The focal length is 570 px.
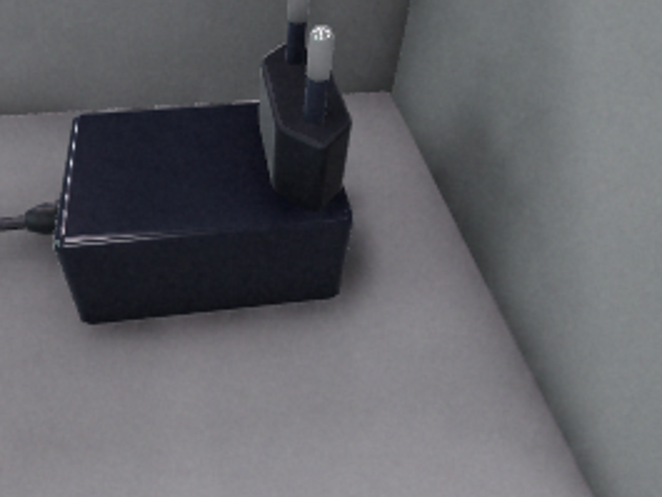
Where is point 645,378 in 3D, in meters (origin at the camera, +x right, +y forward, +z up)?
(0.044, 0.091, -0.018)

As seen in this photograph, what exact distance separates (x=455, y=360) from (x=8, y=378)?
0.086 meters

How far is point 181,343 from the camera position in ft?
0.372

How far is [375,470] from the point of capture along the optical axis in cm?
10.4

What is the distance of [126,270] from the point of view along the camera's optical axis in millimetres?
100

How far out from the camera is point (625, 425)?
97 millimetres

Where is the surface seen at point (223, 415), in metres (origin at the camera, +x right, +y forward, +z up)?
(-0.021, 0.106, -0.030)

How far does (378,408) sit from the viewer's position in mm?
111

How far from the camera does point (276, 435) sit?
10.5 cm

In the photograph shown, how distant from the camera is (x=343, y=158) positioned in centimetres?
10.1

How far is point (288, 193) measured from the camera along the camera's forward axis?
103 mm

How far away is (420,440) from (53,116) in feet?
0.421
